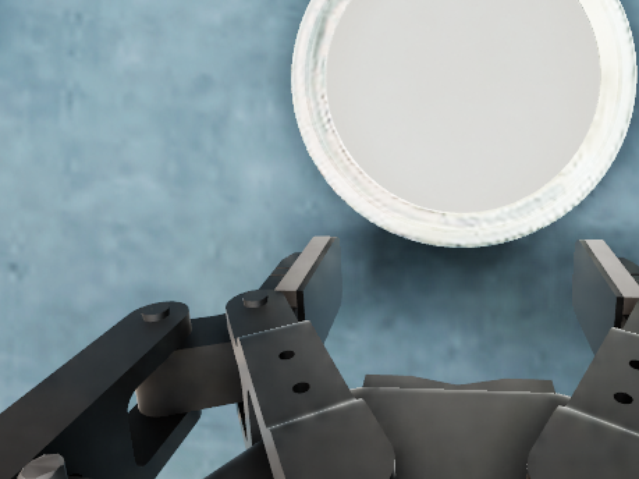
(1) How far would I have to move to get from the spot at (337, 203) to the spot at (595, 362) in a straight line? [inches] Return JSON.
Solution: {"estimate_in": 4.3}
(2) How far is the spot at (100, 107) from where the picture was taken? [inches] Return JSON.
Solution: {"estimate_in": 7.6}
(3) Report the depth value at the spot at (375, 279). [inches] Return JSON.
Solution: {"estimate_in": 6.9}
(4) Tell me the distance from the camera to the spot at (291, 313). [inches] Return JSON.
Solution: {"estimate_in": 4.3}
